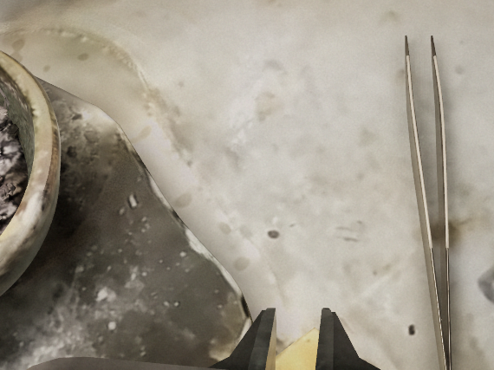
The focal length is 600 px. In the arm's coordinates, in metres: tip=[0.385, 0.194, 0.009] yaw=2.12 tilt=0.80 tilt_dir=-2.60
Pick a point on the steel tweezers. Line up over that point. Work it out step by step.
Steel tweezers: pixel (444, 330)
Spot straight below the gripper: (302, 344)
Offset right in the picture: about 0.052 m
Offset up in the picture: about 0.006 m
Picture right, in the arm's axes = (cos(yaw), sin(yaw)) = (cos(2.12), sin(2.12)) = (-0.522, 0.853)
Picture up, in the arm's axes = (-sin(yaw), cos(yaw)) = (-0.853, -0.522)
Move = offset right * picture right + offset up * picture up = 0.052 * (-0.522, 0.853) + 0.006 * (-0.853, -0.522) = (-0.032, 0.041) m
Target = tip + move = (0.385, 0.194) + (-0.032, 0.041) = (0.353, 0.235) m
Distance to move = sqrt((-0.032)^2 + 0.041^2) = 0.052 m
Already lined up (within 0.02 m)? 0.052 >= 0.02, so no
